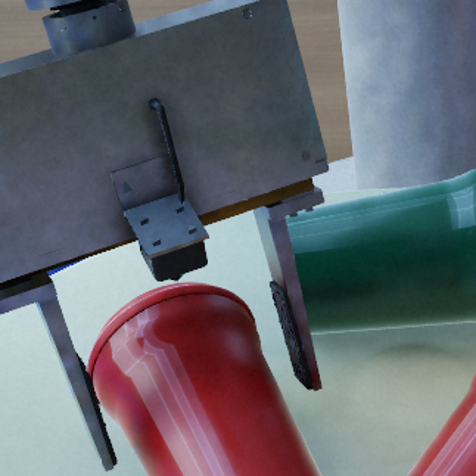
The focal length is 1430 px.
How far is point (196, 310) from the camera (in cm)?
68.3
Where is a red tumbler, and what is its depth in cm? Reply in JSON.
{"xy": [177, 388], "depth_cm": 65.7}
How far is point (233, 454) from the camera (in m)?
0.631
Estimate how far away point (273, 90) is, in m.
0.630
